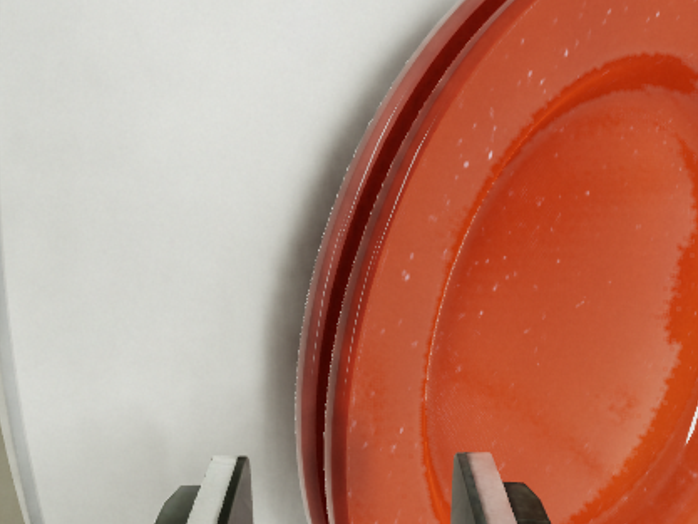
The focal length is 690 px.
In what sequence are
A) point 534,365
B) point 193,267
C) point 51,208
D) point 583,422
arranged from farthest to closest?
point 583,422 → point 534,365 → point 193,267 → point 51,208

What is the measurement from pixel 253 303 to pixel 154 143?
0.047 meters

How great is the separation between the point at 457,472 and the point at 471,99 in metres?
0.084

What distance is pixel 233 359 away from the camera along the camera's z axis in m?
0.175

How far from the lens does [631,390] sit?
0.840 ft

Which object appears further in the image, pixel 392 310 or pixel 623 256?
pixel 623 256

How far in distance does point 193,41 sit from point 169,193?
34 millimetres

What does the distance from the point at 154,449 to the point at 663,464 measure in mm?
220

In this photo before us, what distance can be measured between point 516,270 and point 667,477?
142mm

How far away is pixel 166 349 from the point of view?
0.164 metres

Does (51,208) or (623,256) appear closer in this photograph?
(51,208)

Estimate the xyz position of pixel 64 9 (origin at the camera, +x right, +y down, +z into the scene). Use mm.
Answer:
(-56, -50, 138)

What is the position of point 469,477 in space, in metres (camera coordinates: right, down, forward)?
(0.021, 0.037, 0.117)

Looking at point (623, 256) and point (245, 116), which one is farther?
point (623, 256)

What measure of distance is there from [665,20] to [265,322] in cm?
14.6

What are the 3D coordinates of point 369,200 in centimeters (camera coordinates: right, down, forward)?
(0.5, -1.4, 16.0)

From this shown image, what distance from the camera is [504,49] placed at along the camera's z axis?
16.1 cm

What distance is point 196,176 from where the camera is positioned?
160mm

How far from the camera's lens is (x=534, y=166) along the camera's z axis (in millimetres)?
209

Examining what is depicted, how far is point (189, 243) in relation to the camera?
0.532 ft

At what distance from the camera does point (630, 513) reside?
0.908 ft

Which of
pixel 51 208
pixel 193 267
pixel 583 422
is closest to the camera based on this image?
pixel 51 208

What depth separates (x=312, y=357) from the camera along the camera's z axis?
0.522 ft
